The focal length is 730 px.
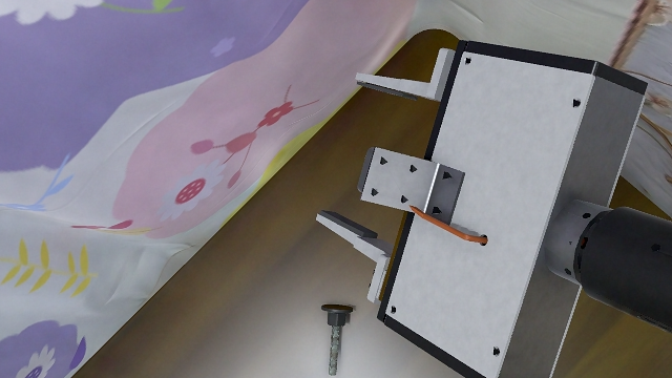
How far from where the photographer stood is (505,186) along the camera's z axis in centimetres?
33.6

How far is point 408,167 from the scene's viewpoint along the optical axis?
0.364m

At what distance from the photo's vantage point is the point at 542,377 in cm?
35.0

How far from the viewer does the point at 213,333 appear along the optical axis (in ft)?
3.080

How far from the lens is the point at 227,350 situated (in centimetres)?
93.2

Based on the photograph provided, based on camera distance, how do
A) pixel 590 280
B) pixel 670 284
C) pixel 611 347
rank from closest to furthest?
pixel 670 284
pixel 590 280
pixel 611 347

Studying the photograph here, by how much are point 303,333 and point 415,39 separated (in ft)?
1.372

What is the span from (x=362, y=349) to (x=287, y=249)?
0.524 ft

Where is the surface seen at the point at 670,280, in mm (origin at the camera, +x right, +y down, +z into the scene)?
(125, 34, 273)

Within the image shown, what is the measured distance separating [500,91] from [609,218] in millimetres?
81

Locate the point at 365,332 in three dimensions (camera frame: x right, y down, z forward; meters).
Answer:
(0.037, 0.179, 0.914)

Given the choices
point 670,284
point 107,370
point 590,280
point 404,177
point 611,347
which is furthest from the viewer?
point 107,370

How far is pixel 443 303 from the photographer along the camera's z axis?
14.02 inches

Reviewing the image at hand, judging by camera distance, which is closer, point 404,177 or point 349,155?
point 404,177

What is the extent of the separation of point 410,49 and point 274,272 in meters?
0.349

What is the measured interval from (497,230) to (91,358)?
2.481 ft

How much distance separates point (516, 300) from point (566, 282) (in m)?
0.032

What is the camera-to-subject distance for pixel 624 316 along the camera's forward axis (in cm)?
87.9

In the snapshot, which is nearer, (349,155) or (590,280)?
(590,280)

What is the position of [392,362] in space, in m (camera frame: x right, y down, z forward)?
(0.069, 0.214, 0.902)

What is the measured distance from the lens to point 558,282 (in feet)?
1.101

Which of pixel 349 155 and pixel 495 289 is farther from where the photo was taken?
pixel 349 155

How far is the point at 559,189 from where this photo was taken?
317 millimetres
